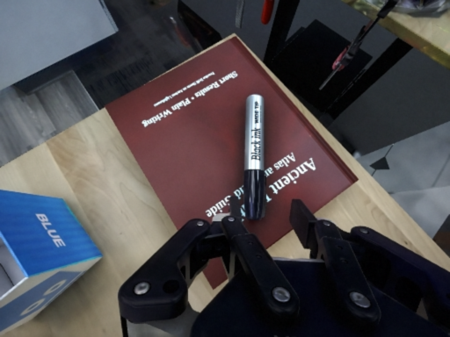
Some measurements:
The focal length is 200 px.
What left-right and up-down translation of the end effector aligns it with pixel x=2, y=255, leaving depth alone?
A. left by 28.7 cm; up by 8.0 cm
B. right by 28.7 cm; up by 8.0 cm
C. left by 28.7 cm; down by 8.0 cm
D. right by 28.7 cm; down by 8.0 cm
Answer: C
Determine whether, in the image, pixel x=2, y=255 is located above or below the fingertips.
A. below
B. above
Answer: A
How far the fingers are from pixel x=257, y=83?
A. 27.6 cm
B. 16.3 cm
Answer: B
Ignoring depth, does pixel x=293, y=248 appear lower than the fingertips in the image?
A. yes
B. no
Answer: A
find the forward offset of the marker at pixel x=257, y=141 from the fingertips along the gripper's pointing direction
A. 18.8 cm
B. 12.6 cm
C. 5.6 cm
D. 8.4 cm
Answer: C
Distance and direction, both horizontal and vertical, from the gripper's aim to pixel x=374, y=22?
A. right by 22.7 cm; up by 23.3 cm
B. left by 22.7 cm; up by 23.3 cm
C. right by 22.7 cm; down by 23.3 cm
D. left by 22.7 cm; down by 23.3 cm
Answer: A
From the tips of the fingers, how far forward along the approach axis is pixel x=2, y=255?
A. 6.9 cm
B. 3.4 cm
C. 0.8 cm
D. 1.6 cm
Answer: B
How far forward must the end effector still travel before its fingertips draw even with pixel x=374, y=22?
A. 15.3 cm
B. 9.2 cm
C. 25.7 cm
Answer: C
